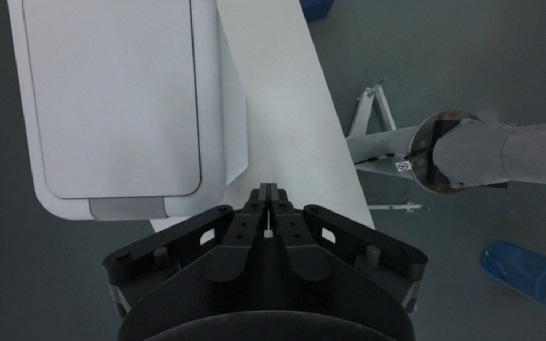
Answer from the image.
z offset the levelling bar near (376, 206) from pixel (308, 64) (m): 0.69
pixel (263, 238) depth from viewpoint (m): 0.09
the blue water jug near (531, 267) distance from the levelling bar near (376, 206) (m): 0.91
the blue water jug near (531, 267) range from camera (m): 1.09
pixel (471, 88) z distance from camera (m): 1.24
